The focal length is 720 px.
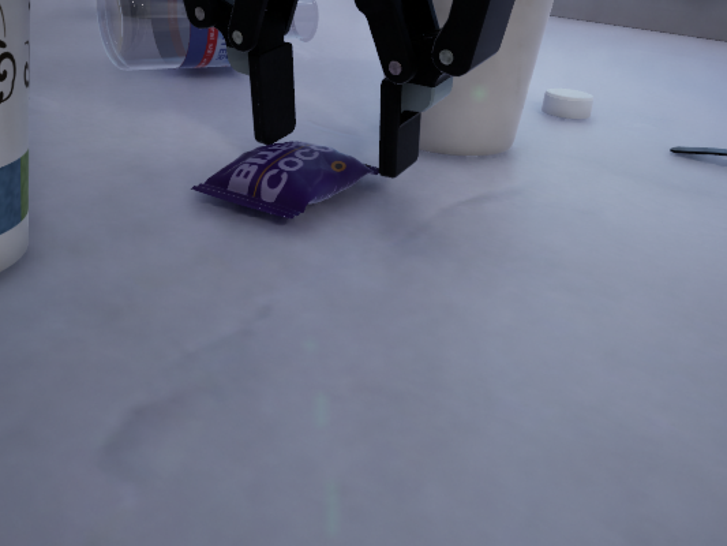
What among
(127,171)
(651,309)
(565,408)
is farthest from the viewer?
(127,171)

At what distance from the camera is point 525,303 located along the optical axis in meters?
0.209

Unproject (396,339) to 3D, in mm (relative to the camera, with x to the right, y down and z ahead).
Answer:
(8, 17, 185)

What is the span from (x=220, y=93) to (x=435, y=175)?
16.9cm

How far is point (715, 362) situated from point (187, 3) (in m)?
0.221

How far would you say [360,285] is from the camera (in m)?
0.210

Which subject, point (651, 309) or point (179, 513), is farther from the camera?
point (651, 309)

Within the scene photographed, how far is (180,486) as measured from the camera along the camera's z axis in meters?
0.131

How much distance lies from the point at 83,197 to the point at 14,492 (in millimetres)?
150

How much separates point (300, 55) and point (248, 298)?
40.3cm

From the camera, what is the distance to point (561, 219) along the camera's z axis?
0.905ft

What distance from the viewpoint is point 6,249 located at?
19.5 centimetres

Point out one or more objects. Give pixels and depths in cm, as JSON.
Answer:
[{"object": "black utensil", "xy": [692, 150], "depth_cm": 37.1}, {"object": "purple wrapped candy", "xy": [296, 179], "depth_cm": 25.1}, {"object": "white bottle cap", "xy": [555, 107], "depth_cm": 43.1}]

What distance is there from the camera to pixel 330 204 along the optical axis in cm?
26.9

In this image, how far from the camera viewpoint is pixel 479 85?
12.66 inches

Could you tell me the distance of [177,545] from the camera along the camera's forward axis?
0.119 metres

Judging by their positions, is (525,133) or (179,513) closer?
(179,513)

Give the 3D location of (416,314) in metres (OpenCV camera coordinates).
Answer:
(0.015, 0.011, 0.198)
